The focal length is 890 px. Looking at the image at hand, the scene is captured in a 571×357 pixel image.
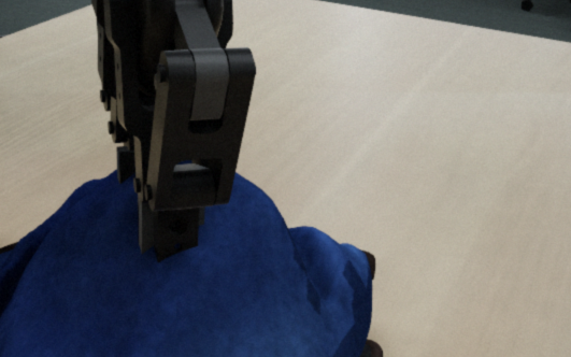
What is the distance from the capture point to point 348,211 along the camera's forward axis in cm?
50.1

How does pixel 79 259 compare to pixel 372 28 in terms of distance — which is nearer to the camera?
pixel 79 259

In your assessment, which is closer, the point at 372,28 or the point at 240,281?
the point at 240,281

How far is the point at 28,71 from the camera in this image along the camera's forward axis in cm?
67.3

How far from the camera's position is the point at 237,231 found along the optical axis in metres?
0.307

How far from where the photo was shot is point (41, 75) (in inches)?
26.23

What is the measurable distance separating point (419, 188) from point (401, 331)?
0.507 feet

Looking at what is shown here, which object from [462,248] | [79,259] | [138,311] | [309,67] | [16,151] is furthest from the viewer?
[309,67]

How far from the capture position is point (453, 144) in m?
0.603

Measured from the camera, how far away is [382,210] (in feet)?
1.657

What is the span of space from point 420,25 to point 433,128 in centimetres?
27.9

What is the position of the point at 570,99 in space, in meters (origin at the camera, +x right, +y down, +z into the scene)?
(0.225, -0.062, 0.707)

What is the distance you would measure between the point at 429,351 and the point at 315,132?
24.7cm

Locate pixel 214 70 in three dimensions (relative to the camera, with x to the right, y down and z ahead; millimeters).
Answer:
(-19, -29, 240)

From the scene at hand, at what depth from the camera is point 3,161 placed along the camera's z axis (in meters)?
0.525

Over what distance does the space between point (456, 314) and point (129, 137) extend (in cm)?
17.9

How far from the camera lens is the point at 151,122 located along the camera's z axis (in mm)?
282

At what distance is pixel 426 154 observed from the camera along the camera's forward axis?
0.584 m

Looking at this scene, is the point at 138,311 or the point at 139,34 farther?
the point at 138,311

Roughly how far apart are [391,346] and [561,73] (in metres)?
0.457

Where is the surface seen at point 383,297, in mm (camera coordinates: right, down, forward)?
(47, 57, 422)

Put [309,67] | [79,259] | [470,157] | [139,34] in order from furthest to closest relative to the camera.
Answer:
[309,67], [470,157], [79,259], [139,34]

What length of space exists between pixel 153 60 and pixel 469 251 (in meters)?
0.254
